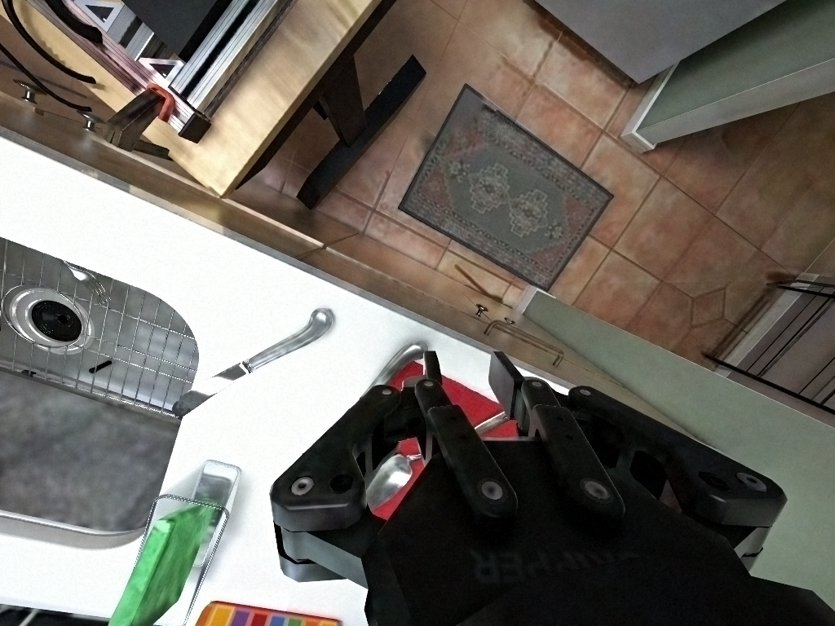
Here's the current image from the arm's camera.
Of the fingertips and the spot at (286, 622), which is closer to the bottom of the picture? the spot at (286, 622)
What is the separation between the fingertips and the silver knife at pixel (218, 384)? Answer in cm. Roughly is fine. 30 centimetres
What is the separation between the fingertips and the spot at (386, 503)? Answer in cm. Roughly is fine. 35 centimetres
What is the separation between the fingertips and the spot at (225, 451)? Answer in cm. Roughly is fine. 36 centimetres
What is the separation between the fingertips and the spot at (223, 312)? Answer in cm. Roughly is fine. 27 centimetres
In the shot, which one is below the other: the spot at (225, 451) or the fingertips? the spot at (225, 451)
